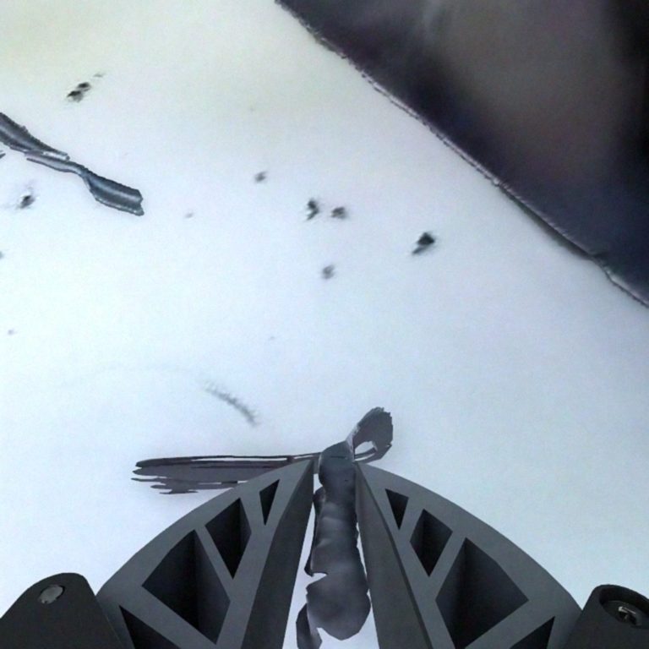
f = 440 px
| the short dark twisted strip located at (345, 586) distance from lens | 9.2 cm |
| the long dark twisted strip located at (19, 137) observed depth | 29.0 cm |
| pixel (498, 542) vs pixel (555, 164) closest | pixel (498, 542) |
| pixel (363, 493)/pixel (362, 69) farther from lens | pixel (362, 69) |
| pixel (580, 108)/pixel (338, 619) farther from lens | pixel (580, 108) |
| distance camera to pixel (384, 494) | 9.0 cm |
